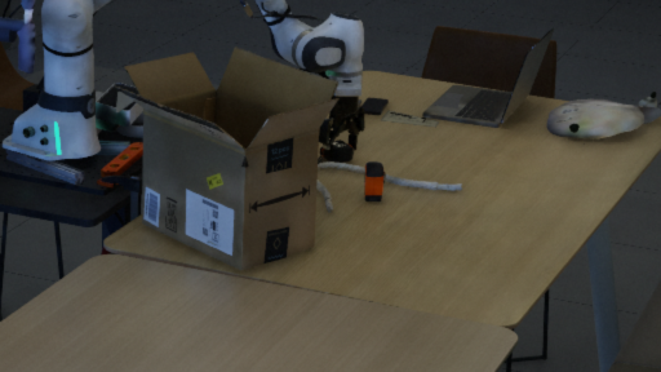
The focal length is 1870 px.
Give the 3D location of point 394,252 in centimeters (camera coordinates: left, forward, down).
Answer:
(-13.4, 392.7, 14.0)

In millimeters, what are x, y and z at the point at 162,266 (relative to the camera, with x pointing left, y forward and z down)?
(343, 3802, 164)

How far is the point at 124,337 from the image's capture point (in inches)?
136.52

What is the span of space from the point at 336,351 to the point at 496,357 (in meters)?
0.296

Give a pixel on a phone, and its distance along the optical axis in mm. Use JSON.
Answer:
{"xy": [368, 107], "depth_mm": 4831}

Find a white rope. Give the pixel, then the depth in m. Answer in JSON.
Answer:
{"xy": [433, 185], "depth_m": 4.293}

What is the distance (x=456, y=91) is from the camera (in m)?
5.002

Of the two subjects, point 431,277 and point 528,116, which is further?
point 528,116

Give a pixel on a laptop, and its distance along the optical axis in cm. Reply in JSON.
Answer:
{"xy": [487, 109], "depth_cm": 485.9}

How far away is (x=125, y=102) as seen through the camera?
4.404m

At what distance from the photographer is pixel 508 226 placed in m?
4.097

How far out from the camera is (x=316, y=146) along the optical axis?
12.620 feet

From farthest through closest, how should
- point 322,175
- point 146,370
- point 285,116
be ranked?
1. point 322,175
2. point 285,116
3. point 146,370

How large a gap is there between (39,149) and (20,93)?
1.537 meters

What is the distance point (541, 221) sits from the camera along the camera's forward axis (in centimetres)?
413.6

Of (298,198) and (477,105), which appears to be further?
(477,105)

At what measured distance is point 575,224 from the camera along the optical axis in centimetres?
413.0

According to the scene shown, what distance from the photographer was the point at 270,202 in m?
3.792

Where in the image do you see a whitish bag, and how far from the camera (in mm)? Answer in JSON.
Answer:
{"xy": [611, 123], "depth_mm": 4668}

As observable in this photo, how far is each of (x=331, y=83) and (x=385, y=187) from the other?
512 millimetres

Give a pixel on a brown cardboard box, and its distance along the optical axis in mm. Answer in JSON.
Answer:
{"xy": [242, 168], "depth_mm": 3719}

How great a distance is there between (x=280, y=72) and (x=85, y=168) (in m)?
0.559
